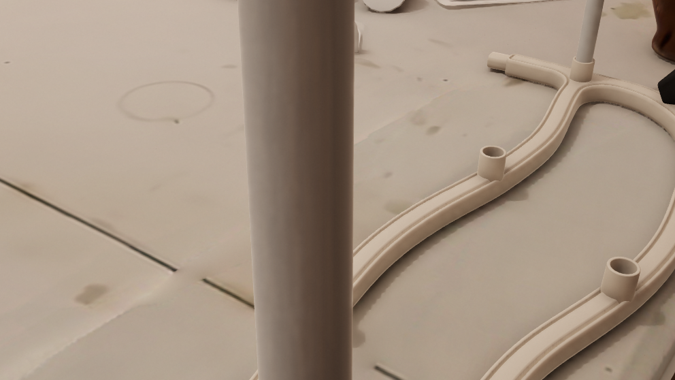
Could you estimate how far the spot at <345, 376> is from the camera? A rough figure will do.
about 9cm

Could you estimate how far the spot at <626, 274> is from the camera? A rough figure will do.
about 36cm

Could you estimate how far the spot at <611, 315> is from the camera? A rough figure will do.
about 36cm

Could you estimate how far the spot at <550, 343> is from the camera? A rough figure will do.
about 34cm

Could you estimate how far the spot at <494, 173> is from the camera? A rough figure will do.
about 45cm

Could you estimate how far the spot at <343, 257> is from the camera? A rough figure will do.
about 8cm

